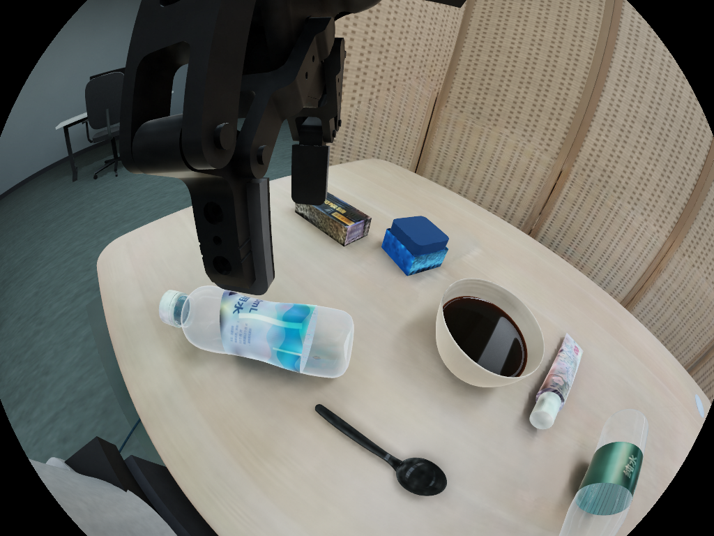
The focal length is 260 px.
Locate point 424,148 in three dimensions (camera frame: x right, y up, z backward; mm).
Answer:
(257, 453, -899)

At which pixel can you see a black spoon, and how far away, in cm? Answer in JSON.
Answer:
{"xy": [427, 482], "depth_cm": 14.5}

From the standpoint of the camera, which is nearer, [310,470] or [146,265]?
[310,470]

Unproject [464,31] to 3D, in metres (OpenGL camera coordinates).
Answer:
(0.373, 0.820, -0.588)

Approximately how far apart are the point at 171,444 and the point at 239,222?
195 millimetres

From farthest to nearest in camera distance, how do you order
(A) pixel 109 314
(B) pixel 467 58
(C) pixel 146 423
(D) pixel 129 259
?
(B) pixel 467 58
(D) pixel 129 259
(A) pixel 109 314
(C) pixel 146 423

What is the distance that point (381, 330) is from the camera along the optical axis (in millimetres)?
258

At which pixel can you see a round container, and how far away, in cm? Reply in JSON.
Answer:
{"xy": [471, 342], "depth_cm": 22.0}

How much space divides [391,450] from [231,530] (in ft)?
0.448

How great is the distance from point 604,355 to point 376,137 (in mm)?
746

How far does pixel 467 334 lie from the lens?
0.227 m

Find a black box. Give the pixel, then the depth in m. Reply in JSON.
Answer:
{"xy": [358, 224], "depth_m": 0.345}

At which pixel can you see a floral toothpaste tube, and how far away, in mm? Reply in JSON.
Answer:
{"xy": [569, 364], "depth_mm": 223}

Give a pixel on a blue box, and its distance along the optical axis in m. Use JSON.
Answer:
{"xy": [413, 246], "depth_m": 0.306}

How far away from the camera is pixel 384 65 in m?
0.525

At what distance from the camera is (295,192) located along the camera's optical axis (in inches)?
6.17

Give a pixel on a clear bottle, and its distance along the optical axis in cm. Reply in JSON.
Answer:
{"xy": [259, 328], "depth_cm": 17.7}

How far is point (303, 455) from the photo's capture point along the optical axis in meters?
0.155

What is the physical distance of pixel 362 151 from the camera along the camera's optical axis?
0.681 m

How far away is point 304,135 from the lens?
0.139m

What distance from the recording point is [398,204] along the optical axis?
480 millimetres

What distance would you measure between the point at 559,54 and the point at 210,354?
1.079 m
